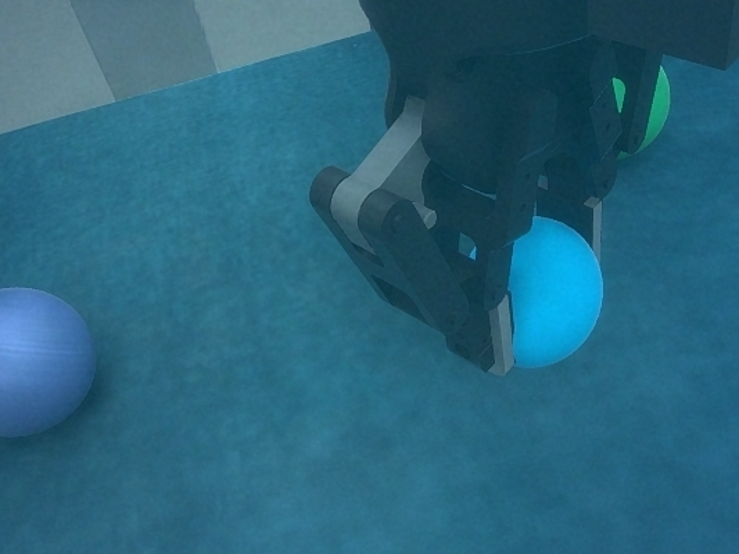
Less than 30 inches between the lens and the large purple ball at pixel [9, 363]? Yes or no? -> yes
Could you check if pixel [485, 351] is closer to the camera than 5 inches? Yes or no? -> no
Could you figure out which of pixel [223, 399] and pixel [178, 4] is farther away? -> pixel [178, 4]
nearer the camera? pixel [366, 464] or pixel [126, 194] -> pixel [366, 464]
Pixel [142, 276] and pixel [522, 117]: which one is nearer to the camera? -> pixel [522, 117]
